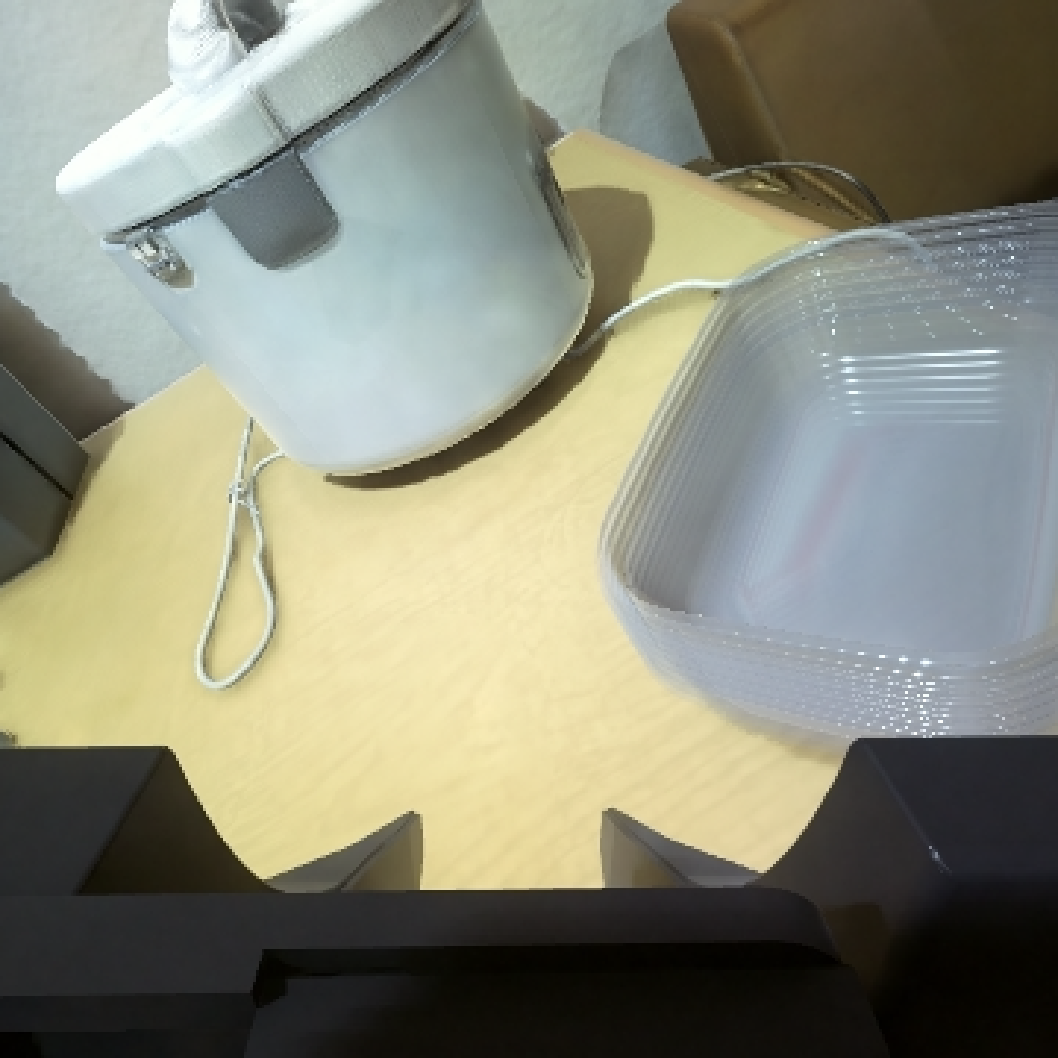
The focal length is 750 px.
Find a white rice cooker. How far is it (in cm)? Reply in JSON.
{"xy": [401, 351], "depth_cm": 41.8}
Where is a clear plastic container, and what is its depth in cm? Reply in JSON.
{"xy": [883, 362], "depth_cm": 32.4}
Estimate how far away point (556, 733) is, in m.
0.321
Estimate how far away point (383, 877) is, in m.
0.113
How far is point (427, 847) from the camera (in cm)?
31.1
